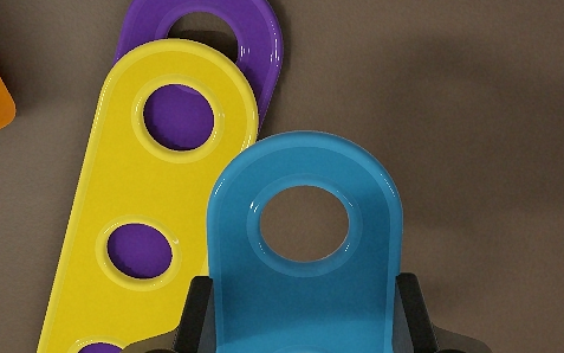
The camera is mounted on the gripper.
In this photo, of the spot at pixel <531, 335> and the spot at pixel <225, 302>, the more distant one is the spot at pixel <531, 335>.
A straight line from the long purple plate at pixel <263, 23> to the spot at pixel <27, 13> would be 3.0 inches long.
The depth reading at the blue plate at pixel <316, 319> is 7.7 inches.
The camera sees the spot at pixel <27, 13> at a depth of 8.9 inches.
